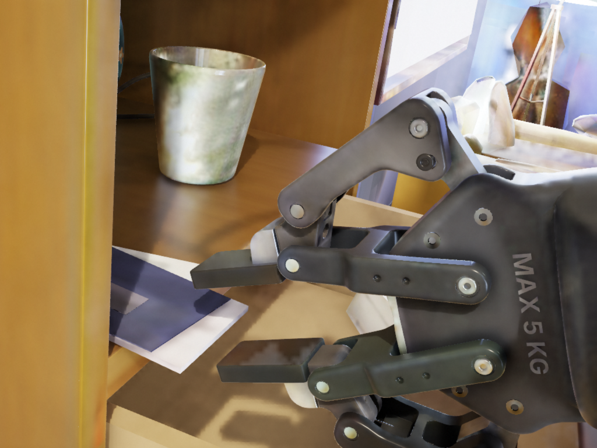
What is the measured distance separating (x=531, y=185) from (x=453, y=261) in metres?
0.030

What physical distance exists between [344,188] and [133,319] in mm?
105

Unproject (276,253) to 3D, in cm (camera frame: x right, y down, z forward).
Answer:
(-0.8, 1.0, 21.6)

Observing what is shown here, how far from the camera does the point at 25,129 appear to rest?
0.617 ft

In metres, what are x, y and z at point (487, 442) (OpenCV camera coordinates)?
(0.060, 0.070, 0.203)

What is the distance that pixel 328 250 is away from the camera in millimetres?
203

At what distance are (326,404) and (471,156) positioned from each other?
10.2cm

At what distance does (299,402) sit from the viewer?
0.231 m

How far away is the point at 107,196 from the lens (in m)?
0.200

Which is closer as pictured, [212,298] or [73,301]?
[73,301]

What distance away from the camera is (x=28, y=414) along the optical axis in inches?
9.01

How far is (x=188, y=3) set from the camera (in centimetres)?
53.8

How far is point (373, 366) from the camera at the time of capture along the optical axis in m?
0.204

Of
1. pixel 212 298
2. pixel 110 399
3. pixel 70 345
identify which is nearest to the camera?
pixel 70 345

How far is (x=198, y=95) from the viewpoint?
371 millimetres

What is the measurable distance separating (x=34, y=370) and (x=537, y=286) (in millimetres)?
168

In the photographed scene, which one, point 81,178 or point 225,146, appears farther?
point 225,146

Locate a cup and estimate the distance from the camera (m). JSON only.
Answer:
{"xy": [192, 141], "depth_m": 0.386}
